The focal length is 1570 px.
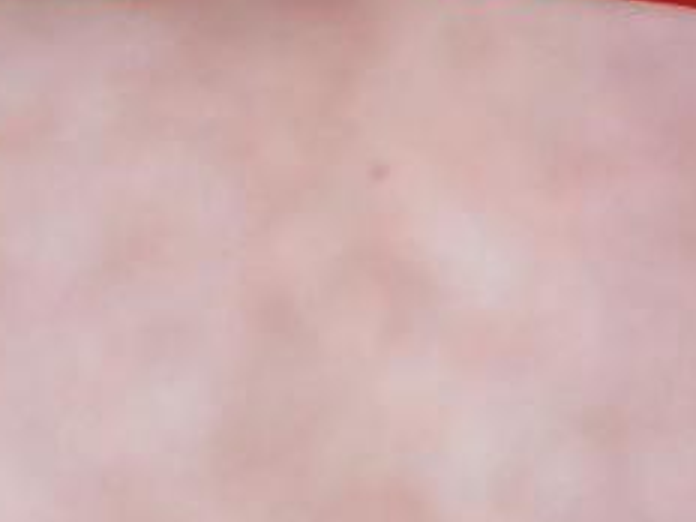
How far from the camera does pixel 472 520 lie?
0.073 metres

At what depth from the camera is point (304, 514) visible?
2.90 inches

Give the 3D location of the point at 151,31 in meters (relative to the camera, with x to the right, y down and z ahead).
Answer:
(-0.010, -0.011, 0.076)

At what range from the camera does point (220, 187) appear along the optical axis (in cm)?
7.5

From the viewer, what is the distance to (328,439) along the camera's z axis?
0.074 metres

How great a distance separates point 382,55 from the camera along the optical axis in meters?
0.075

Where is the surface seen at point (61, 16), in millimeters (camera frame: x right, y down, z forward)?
(-14, -12, 77)

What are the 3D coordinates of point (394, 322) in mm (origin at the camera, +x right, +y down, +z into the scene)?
(2, 3, 74)

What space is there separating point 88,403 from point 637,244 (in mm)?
27

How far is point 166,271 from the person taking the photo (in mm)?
75

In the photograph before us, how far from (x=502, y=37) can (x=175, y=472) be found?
26mm

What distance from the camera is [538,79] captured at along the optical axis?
0.243 ft

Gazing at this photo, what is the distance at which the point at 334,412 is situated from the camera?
0.242 ft

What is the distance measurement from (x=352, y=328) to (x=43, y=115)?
0.018 meters

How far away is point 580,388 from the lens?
0.073 metres

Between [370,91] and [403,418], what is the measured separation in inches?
0.61
